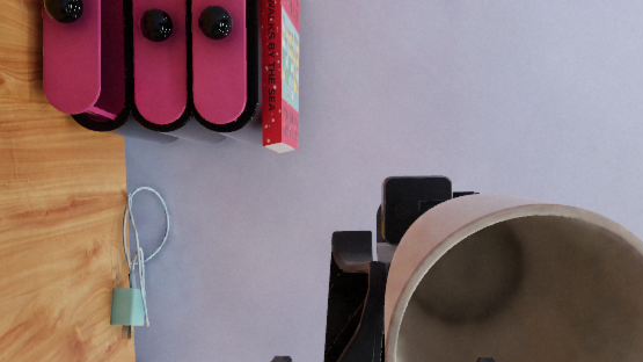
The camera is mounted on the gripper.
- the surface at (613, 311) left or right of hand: right
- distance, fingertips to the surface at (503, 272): 0.133 m
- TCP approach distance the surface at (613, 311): 0.042 m
